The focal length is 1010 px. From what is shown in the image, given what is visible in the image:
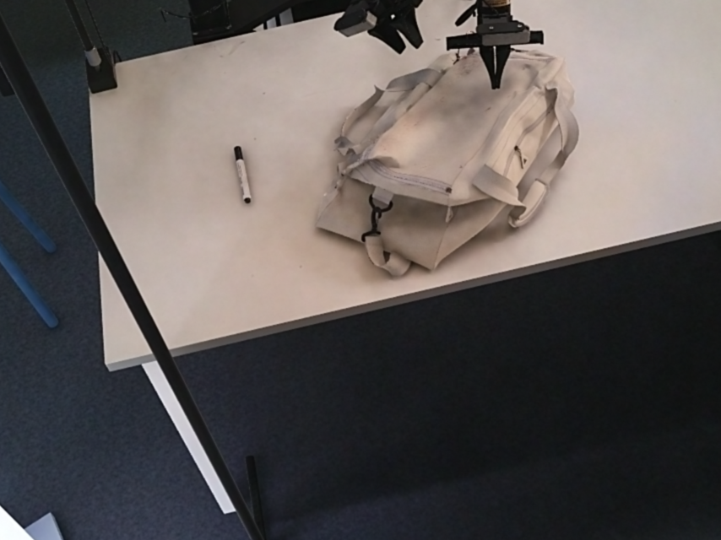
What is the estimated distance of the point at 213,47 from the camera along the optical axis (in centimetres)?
210.7

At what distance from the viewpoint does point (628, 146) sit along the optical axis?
1820mm

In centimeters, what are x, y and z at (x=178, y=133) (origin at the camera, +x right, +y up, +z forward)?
(-35.6, 26.7, 196.7)

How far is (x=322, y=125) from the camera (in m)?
1.937

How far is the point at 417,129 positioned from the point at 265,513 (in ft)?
3.308

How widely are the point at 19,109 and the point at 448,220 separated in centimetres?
199.0

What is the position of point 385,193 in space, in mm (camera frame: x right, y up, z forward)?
(42, 128, 1692)

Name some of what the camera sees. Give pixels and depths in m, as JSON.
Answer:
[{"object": "cream bag", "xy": [437, 135], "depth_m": 1.732}]

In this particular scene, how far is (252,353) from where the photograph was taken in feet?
8.333

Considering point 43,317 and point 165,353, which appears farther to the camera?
point 43,317

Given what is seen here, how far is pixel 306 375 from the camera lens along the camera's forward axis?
97.88 inches

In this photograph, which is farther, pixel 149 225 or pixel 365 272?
pixel 149 225

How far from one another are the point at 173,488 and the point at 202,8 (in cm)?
109.0

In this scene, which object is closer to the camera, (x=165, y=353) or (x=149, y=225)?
(x=165, y=353)

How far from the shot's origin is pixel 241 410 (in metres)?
2.447

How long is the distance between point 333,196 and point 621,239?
1.638ft

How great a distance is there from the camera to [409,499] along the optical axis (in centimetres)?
226.4

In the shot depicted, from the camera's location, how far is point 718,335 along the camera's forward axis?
7.959 feet
